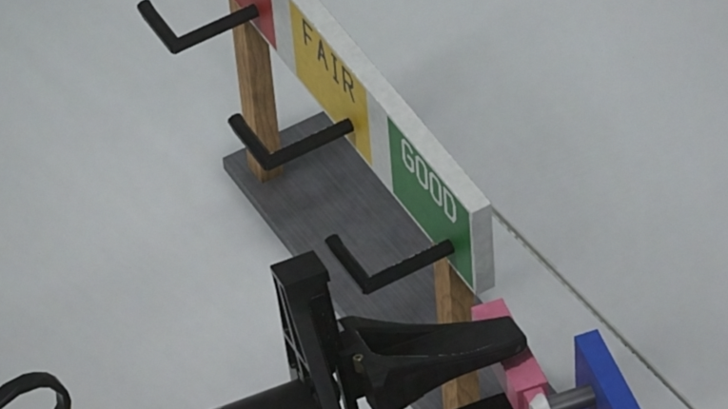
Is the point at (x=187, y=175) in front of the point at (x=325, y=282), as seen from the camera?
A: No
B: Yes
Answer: A: No
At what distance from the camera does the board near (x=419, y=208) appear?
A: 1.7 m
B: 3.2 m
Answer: A: 1.7 m
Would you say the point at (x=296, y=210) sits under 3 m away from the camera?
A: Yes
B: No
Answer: A: Yes
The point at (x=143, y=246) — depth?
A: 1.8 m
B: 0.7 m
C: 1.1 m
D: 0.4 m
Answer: A: 1.8 m
